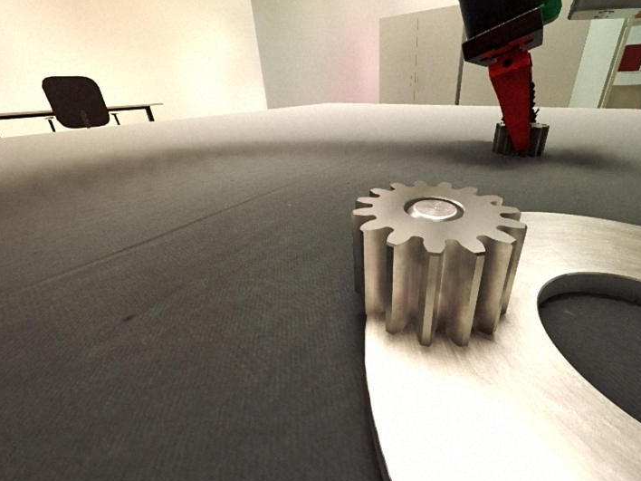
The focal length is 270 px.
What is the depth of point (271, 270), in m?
0.10
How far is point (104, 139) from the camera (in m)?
0.39
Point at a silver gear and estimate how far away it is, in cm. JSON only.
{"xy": [412, 254], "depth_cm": 6.0}
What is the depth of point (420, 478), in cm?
4.1
